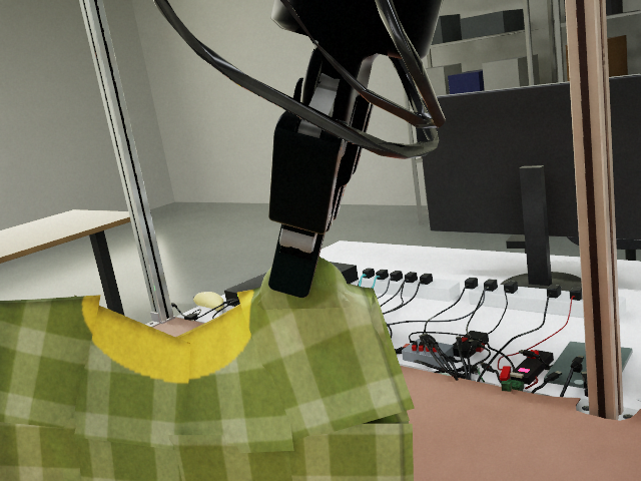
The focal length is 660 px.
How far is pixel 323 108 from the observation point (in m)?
0.272

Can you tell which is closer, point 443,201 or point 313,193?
point 313,193

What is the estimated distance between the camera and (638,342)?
1.256 m

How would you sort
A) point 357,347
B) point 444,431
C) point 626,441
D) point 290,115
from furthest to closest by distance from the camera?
1. point 444,431
2. point 626,441
3. point 357,347
4. point 290,115

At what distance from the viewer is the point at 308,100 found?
0.922 ft

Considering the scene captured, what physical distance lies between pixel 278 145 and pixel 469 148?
1.418 metres

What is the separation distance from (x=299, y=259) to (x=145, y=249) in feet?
4.739

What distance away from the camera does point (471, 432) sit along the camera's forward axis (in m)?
1.041

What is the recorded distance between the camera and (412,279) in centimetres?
167.1

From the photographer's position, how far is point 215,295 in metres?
1.821

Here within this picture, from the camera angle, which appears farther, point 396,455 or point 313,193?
point 396,455

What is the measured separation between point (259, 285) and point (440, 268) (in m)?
0.510

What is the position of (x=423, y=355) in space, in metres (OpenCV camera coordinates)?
(0.202, 0.226, 1.298)

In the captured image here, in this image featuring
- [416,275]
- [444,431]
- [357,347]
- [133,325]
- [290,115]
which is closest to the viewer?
[290,115]

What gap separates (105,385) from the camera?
15.07 inches

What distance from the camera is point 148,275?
5.683 ft

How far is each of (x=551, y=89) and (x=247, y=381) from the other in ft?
4.200

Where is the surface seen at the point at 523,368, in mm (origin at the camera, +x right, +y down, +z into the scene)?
(368, 231, 1196)

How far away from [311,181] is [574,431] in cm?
87.9

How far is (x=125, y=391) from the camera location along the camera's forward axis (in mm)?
381

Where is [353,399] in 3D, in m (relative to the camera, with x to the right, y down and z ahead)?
(0.018, 0.086, 0.355)

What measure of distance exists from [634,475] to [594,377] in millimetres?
161

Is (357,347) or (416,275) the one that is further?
(416,275)
